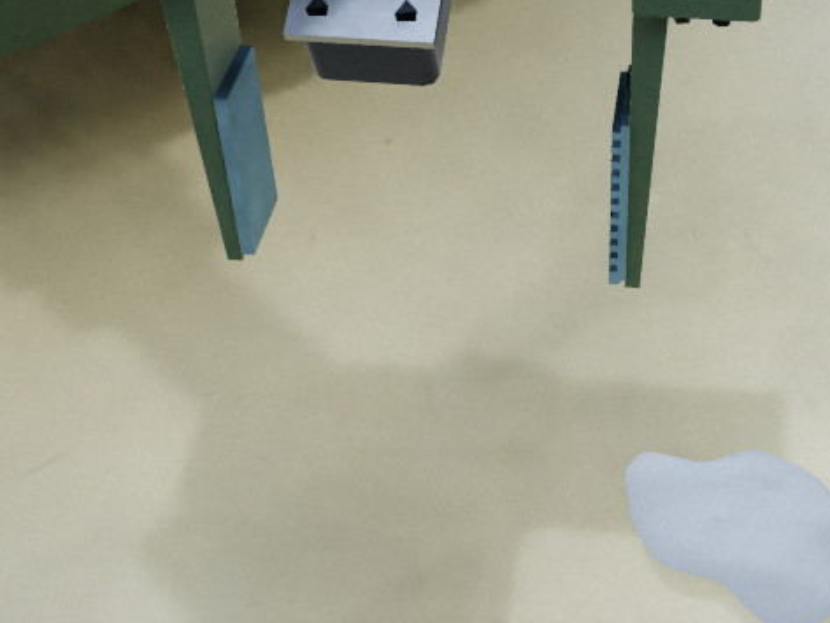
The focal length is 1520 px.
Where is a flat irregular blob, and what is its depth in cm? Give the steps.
Pixel: (801, 543)
Edge pixels: (712, 579), (780, 459)
Apparent size = sqrt((780 - 712)^2 + (579 - 459)^2) = 138 px
Physical size: about 3.7 cm
Distance from the camera = focal length * physical size / apparent size = 1520 * 3.7 / 138 = 40.8 cm
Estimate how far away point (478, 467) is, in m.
0.427
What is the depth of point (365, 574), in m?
0.406
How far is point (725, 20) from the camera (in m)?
0.301
